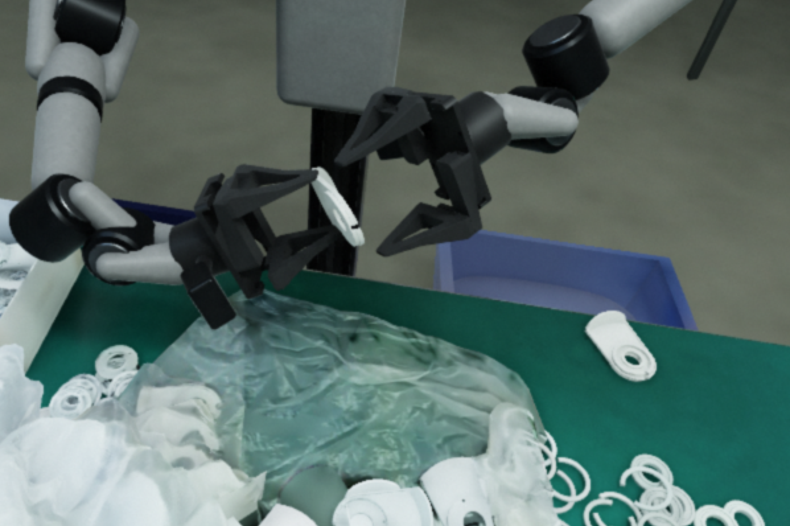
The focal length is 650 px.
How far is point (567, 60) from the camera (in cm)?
57.2
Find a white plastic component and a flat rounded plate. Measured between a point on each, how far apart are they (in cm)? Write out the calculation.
White plastic component: at (404, 517), depth ~ 61.8 cm
Flat rounded plate: at (337, 208), depth ~ 51.5 cm
Gap in the image plane ~ 29.1 cm
Depth gap = 61.8 - 51.5 = 10.3 cm
Straight-line distance = sqrt(gap in the image plane**2 + depth gap**2) = sqrt(29.1**2 + 10.3**2) = 30.9 cm
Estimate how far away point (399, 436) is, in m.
0.685
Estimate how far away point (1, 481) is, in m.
0.505
